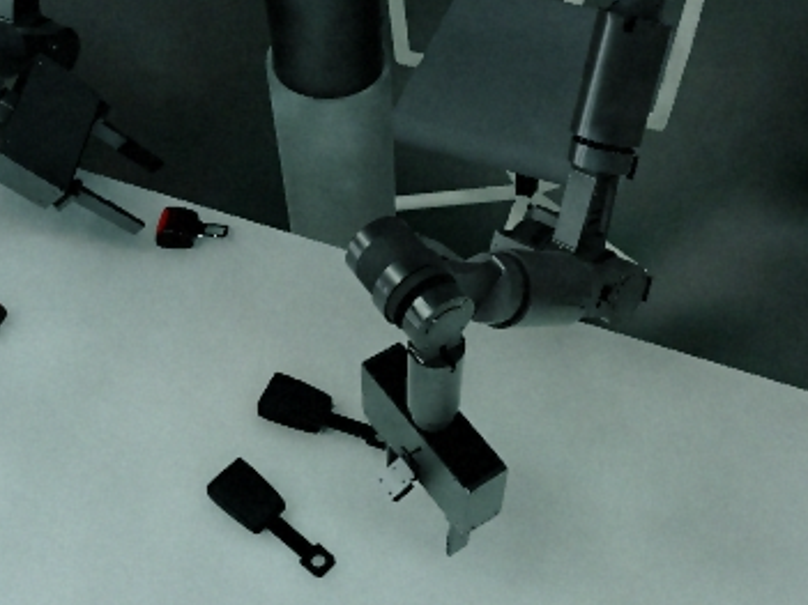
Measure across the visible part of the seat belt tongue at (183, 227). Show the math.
Actual span ≈ 8.8 cm
Edges: (156, 227), (229, 227)
Span in pixels = 229 - 156 = 73 px
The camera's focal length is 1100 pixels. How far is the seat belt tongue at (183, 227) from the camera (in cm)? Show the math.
Depth = focal length · actual span / span in pixels = 1100 · 8.8 / 73 = 132.6 cm
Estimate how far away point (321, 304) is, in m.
1.354
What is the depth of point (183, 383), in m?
1.275
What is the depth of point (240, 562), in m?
1.152
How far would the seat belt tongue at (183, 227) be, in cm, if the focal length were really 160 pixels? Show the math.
Depth = focal length · actual span / span in pixels = 160 · 8.8 / 73 = 19.3 cm
